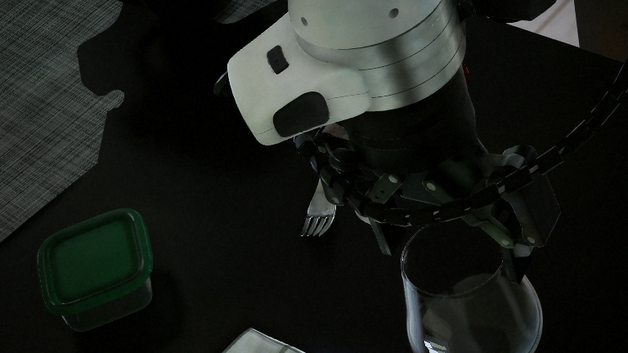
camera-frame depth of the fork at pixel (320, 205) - 1.127 m.
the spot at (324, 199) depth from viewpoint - 1.129 m.
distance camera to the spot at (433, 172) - 0.832 m.
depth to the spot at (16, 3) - 1.464 m.
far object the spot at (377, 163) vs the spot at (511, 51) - The spot at (511, 51).
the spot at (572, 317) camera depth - 0.983 m.
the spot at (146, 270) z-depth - 1.081 m.
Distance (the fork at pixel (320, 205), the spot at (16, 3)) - 0.501 m.
